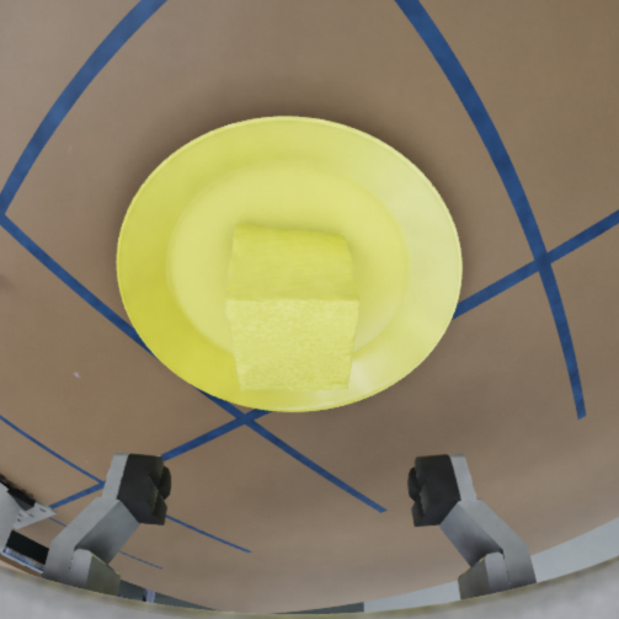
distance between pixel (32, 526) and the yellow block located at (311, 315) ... 29.5 inches.
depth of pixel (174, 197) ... 7.2 inches.
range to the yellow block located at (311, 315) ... 6.2 inches.
